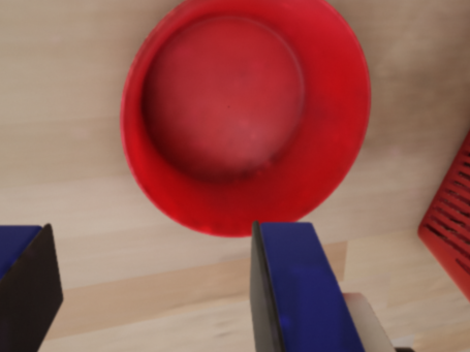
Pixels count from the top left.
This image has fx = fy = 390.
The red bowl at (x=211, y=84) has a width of 4.7 inches.
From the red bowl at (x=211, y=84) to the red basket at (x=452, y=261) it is 7.4 inches.
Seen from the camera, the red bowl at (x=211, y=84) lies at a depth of 8.3 inches.
